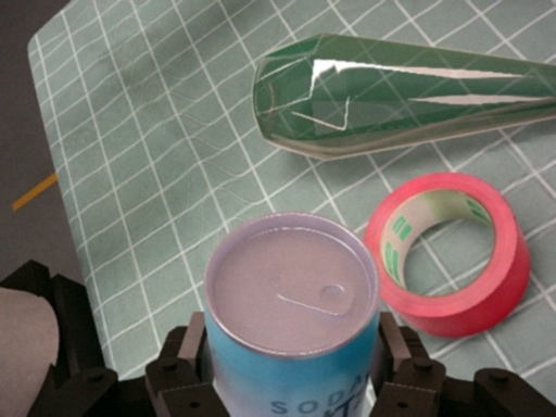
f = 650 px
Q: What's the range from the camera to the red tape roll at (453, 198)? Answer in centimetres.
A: 44.2 centimetres
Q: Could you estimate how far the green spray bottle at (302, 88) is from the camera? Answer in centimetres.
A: 47.0 centimetres
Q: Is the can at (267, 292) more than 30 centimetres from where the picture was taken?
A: no
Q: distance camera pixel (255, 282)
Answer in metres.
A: 0.186 metres
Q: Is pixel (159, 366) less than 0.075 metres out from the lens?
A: no
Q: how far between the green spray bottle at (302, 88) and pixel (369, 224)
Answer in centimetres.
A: 10.9 centimetres
